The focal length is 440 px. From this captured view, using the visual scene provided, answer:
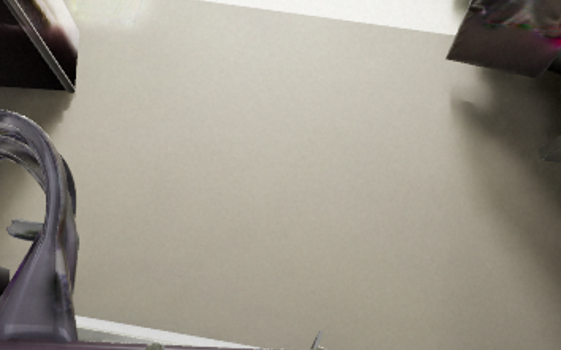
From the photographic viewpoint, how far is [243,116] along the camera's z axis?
61.21 inches

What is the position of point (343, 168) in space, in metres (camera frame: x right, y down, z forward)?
(0.208, -0.024, 1.515)

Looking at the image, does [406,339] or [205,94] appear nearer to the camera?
[406,339]

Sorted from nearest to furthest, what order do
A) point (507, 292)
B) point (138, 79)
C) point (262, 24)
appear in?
point (507, 292) → point (138, 79) → point (262, 24)

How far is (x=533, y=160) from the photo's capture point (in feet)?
5.193

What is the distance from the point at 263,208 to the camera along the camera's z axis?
4.734 feet

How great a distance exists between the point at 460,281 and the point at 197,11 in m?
1.348

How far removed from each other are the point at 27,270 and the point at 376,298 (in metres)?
1.313

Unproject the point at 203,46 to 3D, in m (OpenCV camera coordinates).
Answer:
(-0.298, -0.494, 1.646)

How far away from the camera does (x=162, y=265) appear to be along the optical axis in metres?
1.352

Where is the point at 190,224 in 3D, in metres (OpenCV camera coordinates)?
(-0.292, 0.156, 1.404)

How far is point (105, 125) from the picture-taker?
149.9 cm

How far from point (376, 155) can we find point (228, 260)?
616mm

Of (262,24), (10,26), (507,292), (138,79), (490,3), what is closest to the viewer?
(10,26)

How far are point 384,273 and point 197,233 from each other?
1.962 ft

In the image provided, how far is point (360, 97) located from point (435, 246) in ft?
1.884

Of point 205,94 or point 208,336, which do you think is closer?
point 208,336

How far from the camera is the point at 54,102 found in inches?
59.64

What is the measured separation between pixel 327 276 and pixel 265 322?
23.5 centimetres

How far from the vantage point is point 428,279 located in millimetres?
1408

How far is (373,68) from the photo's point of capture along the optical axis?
1.668 m

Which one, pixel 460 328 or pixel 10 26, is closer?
pixel 10 26

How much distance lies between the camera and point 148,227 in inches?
54.67
